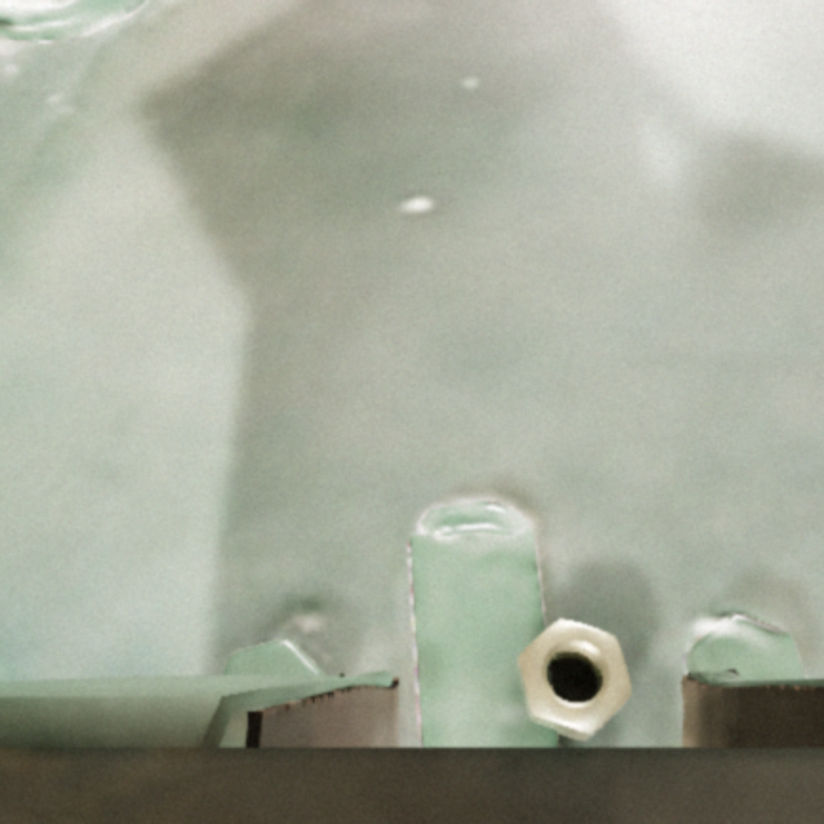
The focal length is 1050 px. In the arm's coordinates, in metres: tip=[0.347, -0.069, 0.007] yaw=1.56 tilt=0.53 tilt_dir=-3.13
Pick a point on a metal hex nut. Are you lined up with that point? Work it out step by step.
Metal hex nut: pixel (592, 645)
Going straight down, the gripper lands at: (505, 785)
Offset right in the image ≈ 0.013 m
Offset up in the image ≈ 0.019 m
Image right, in the arm's axes = (cos(yaw), sin(yaw)) = (cos(1.56), sin(1.56)) = (0.011, 1.000)
Image up, in the arm's axes = (-sin(yaw), cos(yaw)) = (-1.000, 0.011)
Move = offset right * image right + offset up * image up = 0.013 * (0.011, 1.000) + 0.019 * (-1.000, 0.011) = (-0.019, 0.013) m
New position = tip + move = (0.347, -0.069) + (-0.019, 0.013) = (0.328, -0.056) m
Length of the move = sqrt((-0.019)^2 + 0.013^2) = 0.023 m
Lined up (within 0.02 m)? 0.023 >= 0.02, so no
